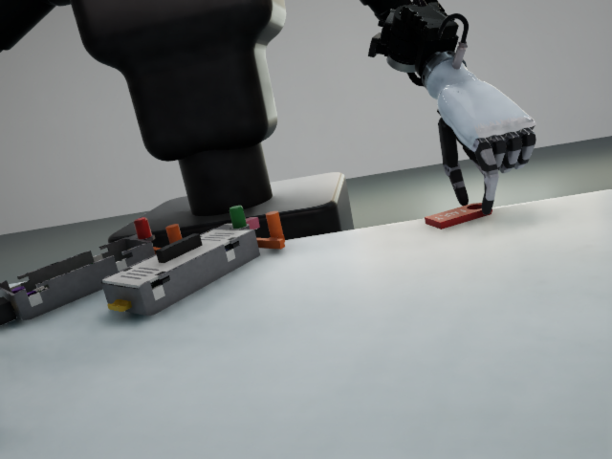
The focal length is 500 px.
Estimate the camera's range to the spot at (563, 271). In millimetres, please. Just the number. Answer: 394
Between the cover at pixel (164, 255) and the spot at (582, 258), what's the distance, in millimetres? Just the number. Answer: 380
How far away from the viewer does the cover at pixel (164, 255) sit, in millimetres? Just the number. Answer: 508
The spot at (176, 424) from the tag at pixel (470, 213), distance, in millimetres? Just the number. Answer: 386
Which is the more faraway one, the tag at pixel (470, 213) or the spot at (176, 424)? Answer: tag at pixel (470, 213)
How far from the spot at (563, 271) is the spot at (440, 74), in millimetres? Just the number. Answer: 291
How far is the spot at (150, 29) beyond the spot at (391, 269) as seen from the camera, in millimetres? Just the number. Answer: 279
